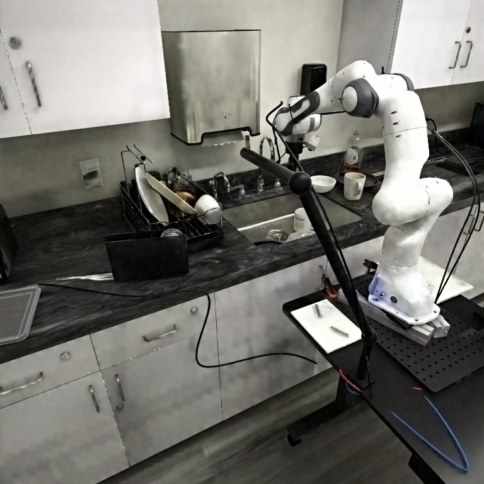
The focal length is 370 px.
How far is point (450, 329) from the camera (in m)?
1.139
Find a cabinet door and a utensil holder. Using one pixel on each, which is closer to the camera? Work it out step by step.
Cabinet door: at (159, 408), depth ≈ 135.3 cm
Utensil holder: at (172, 261), depth ≈ 117.4 cm
Compare the depths: 117.4 < 135.3
Answer: utensil holder
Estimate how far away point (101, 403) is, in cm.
120.6
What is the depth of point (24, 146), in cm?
130.9
